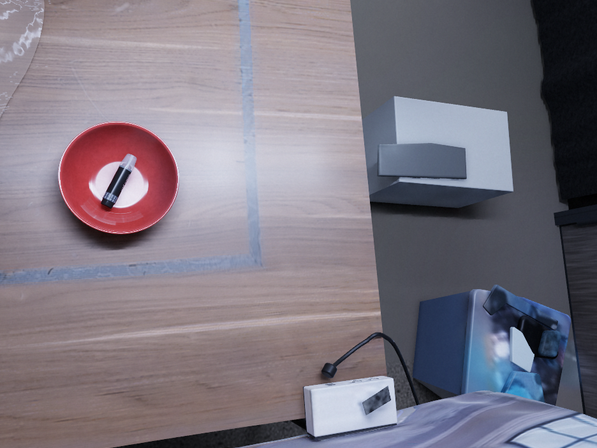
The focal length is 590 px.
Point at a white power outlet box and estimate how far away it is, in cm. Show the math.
Pixel: (366, 408)
Endpoints: (304, 413), (395, 400)
Apparent span = √((395 - 304)² + (413 - 400)²) = 92 px
True span ≈ 14.6 cm
Depth = focal length · true span / apparent span = 590 · 14.6 / 92 = 93.6 cm
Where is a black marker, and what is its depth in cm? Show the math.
Pixel: (108, 201)
Endpoints: (105, 206), (125, 168)
Apparent span = √((125 - 105)² + (206 - 168)²) = 43 px
True span ≈ 6.3 cm
Depth = focal length · true span / apparent span = 590 · 6.3 / 43 = 86.4 cm
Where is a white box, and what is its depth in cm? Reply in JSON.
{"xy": [407, 131], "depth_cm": 170.1}
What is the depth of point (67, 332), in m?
0.84
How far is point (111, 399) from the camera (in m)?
0.85
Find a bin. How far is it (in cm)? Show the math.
Pixel: (461, 337)
Endpoints: (416, 336), (565, 351)
Apparent span = √((565 - 416)² + (351 - 336)²) = 150 px
True span ≈ 45.1 cm
Depth = focal length · true span / apparent span = 590 · 45.1 / 150 = 177.4 cm
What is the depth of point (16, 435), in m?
0.80
